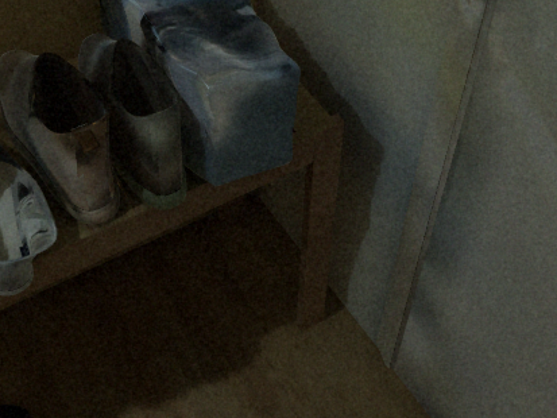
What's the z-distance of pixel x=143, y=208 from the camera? 90.4 centimetres
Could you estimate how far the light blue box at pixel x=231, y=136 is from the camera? 86.6 centimetres
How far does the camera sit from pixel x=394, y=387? 127.9 centimetres
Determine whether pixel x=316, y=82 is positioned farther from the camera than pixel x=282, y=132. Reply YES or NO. YES
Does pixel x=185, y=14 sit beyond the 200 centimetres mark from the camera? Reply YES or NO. NO
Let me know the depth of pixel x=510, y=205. 85.7 centimetres
